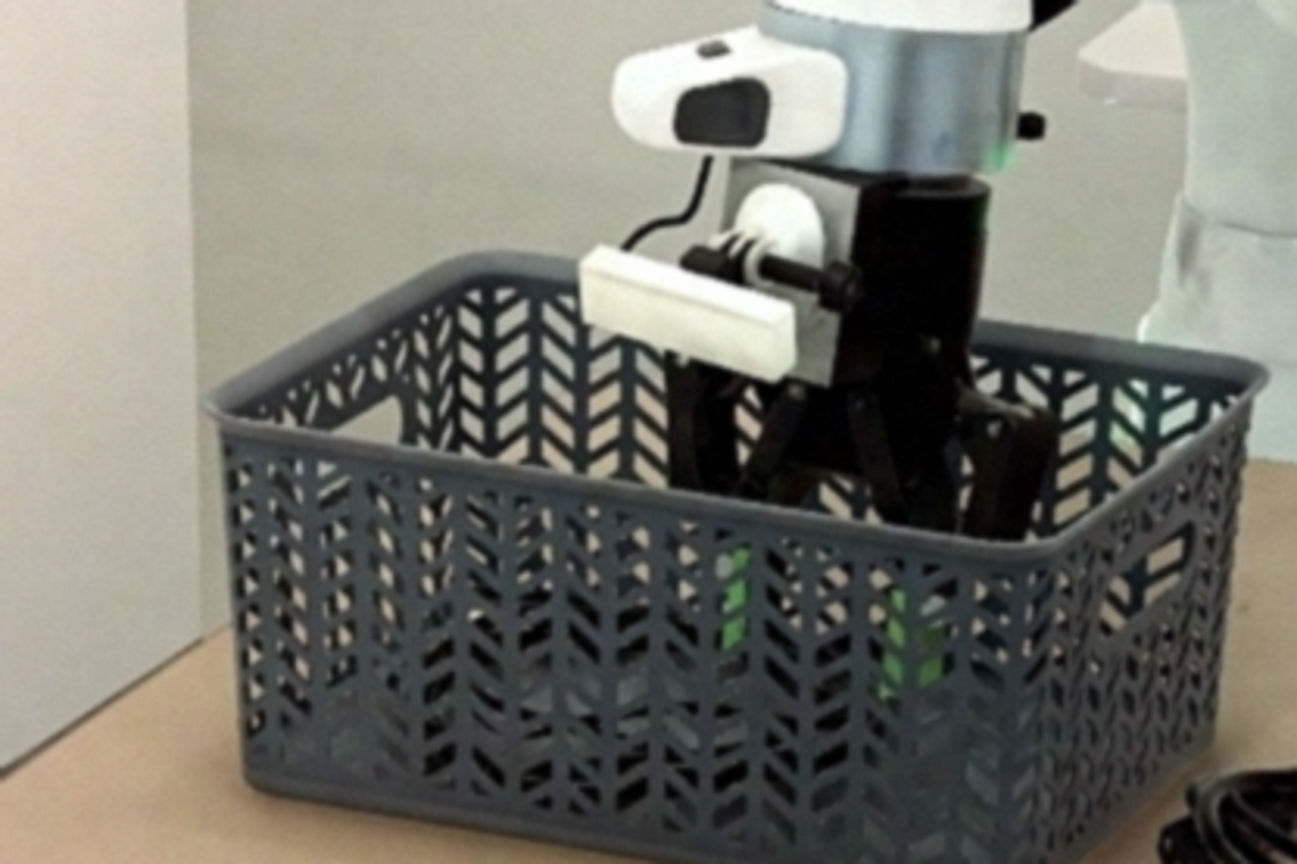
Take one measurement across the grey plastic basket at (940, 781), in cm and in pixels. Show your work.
Physical span ≈ 33.8 cm
Edge pixels: (225, 507), (1224, 654)
Span in pixels = √((1224 - 225)² + (654 - 507)²) = 1010 px
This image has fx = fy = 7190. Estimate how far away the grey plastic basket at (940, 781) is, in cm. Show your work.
Depth = focal length · physical span / span in pixels = 7190 · 33.8 / 1010 = 240.6 cm
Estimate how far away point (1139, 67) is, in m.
3.670
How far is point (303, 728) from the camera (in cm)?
237.6
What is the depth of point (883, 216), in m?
2.316
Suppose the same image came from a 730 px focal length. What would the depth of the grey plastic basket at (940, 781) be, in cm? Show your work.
Depth = focal length · physical span / span in pixels = 730 · 33.8 / 1010 = 24.4 cm
